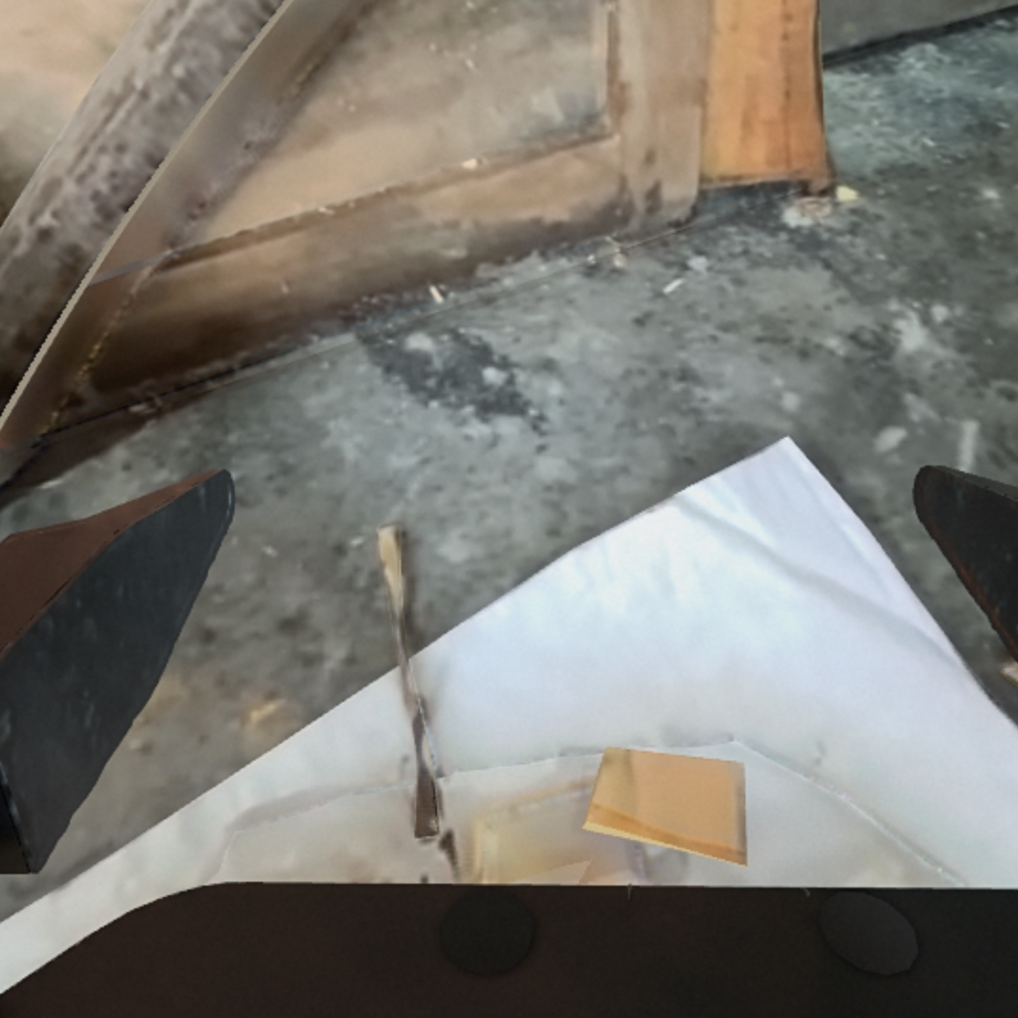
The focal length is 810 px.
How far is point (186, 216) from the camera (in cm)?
35.5
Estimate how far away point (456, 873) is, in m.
0.262
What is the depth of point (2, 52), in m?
0.293
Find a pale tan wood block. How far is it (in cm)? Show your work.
Pixel: (636, 780)
Edges: (596, 780), (745, 814)
Span in pixels = √((745 - 596)² + (814 - 780)²) = 153 px
Actual span ≈ 4.9 cm
Distance from the camera = focal length × actual span / span in pixels = 810 × 4.9 / 153 = 25.9 cm
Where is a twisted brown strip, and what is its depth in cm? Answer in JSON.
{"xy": [422, 829], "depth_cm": 27.6}
